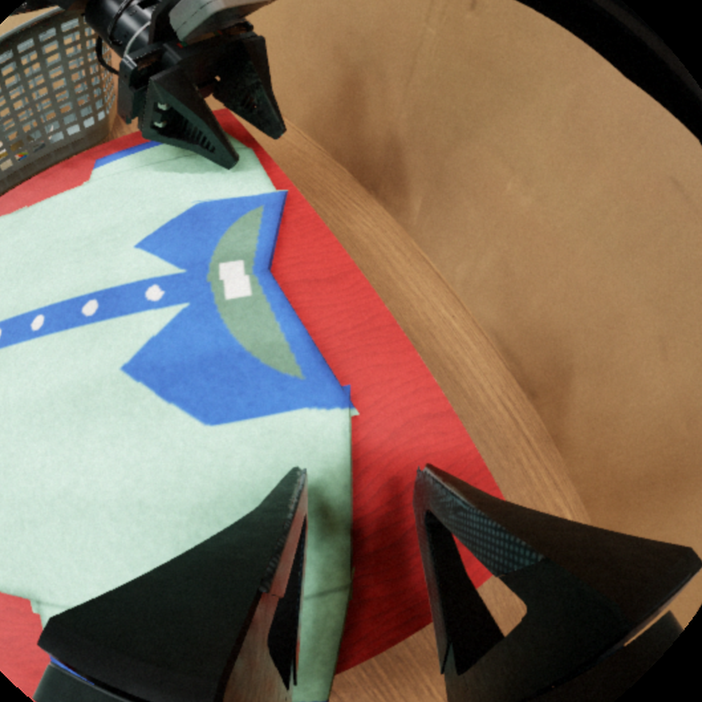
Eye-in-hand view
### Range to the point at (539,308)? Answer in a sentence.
I'd say 20.7 cm.

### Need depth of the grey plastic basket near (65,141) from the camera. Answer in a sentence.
It's about 27.7 cm away.

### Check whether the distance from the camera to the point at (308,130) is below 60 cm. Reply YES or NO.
YES

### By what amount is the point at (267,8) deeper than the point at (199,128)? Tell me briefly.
14.9 cm.

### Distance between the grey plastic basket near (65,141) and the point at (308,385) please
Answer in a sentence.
I'd say 59.3 cm.

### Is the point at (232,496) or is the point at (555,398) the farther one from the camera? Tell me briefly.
The point at (555,398), by depth.

